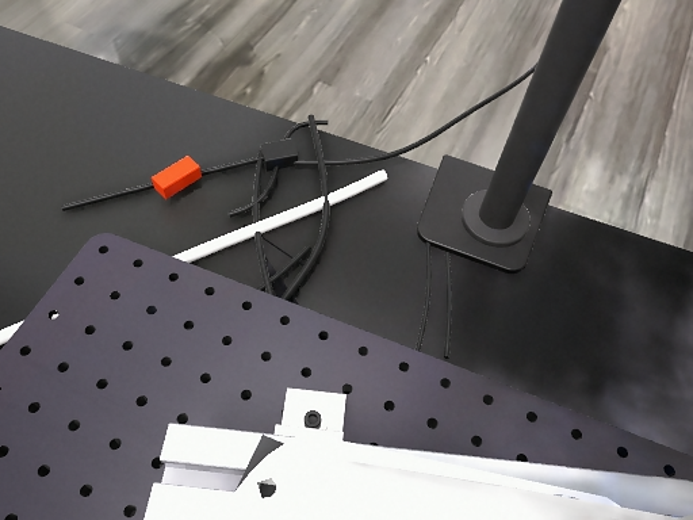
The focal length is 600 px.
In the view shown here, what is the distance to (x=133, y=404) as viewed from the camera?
328mm

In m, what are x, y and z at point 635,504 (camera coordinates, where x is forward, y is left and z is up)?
(0.270, -0.130, -0.110)

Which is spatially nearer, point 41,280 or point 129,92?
point 41,280

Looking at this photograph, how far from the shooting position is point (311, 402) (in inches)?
12.87

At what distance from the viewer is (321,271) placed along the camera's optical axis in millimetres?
397

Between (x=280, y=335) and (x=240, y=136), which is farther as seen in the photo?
(x=240, y=136)

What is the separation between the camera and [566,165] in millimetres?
1574

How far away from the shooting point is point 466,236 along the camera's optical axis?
412mm

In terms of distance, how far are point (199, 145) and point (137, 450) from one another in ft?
0.760

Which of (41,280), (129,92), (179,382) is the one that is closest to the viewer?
(179,382)

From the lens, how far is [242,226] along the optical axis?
1.355 feet

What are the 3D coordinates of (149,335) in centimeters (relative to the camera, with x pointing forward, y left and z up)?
(35.1, 11.5, -4.4)

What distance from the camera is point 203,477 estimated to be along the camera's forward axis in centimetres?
27.9

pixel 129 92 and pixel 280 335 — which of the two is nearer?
pixel 280 335

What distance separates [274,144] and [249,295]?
12.9 cm

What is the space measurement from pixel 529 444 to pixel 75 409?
0.248 metres

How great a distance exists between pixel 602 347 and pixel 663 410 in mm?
49

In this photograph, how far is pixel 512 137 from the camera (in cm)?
35.0

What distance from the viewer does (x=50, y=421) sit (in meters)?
0.320

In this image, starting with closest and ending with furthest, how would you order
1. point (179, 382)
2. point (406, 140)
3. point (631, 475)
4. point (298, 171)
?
point (631, 475), point (179, 382), point (298, 171), point (406, 140)

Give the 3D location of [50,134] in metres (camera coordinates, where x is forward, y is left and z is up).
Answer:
(0.450, 0.223, 0.094)

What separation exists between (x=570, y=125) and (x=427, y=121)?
40.2 cm

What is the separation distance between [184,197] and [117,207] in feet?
0.152
